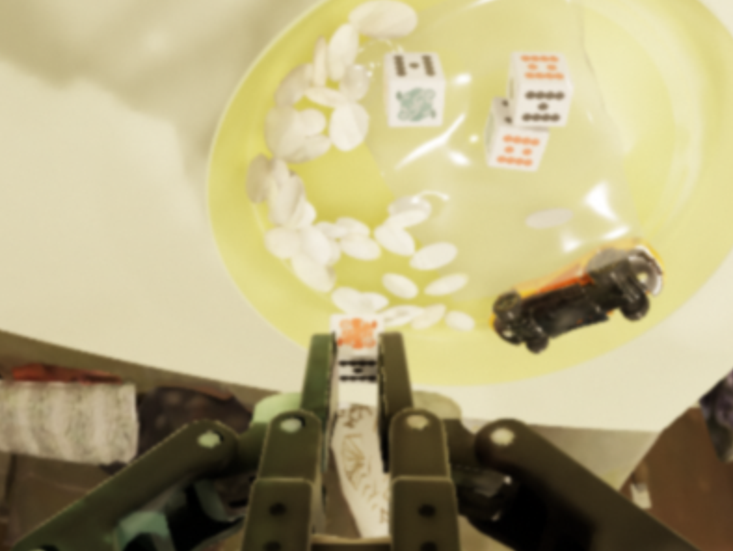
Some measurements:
side shift to align with the clear plastic wrapper @ (495, 138) - Right by 3.9 cm
the clear plastic wrapper @ (495, 138) z distance from camera - 17.2 cm
Cam-frame TCP up/down to face the clear plastic wrapper @ (495, 138) - Up
